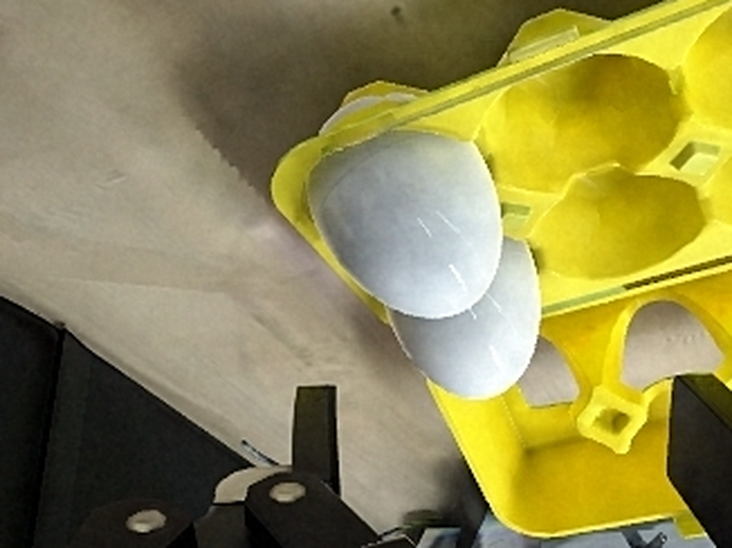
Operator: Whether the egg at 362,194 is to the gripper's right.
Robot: No
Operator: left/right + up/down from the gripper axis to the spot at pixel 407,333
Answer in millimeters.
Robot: Left 11 mm, down 11 mm
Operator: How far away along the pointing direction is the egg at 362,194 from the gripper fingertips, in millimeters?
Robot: About 49 mm
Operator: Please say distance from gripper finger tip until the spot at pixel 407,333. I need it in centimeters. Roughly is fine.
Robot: About 8 cm
